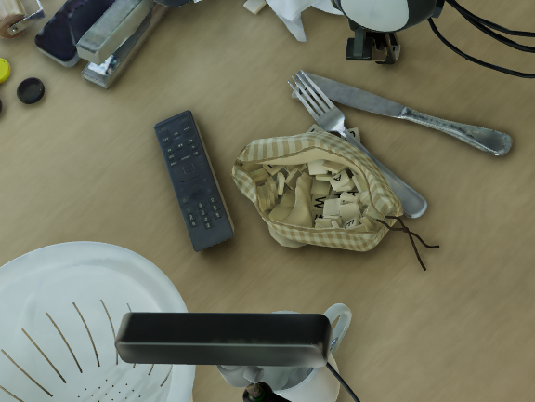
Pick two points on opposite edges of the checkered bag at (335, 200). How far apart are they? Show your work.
Real span ~ 11.2 cm
Edges: (328, 246), (346, 141)
Apparent span = sqrt((346 - 328)**2 + (246 - 141)**2) = 107 px
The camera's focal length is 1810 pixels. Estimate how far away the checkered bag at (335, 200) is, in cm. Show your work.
Depth = focal length * real span / apparent span = 1810 * 11.2 / 107 = 189.5 cm
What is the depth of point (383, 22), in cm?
160.6
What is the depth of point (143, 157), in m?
1.945
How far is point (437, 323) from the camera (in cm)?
173.6
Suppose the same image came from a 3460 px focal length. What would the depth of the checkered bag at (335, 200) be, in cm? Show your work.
Depth = focal length * real span / apparent span = 3460 * 11.2 / 107 = 362.2 cm
